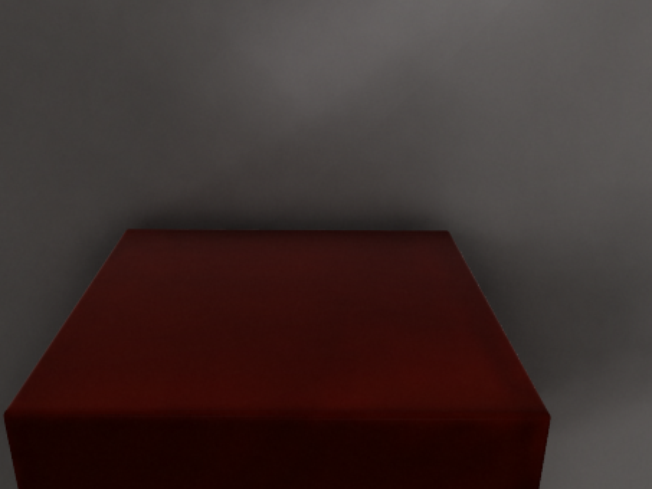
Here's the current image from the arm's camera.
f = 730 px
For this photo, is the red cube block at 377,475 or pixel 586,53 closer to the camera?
The red cube block at 377,475, by the look of it.
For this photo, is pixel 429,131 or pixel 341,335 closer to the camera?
Pixel 341,335, by the look of it.
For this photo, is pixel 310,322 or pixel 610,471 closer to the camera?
Pixel 310,322, by the look of it.
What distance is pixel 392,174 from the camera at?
Roughly 11 cm from the viewpoint.
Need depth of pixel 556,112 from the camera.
Somewhere near 11 cm.
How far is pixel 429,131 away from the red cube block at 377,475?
Looks like 6 cm.
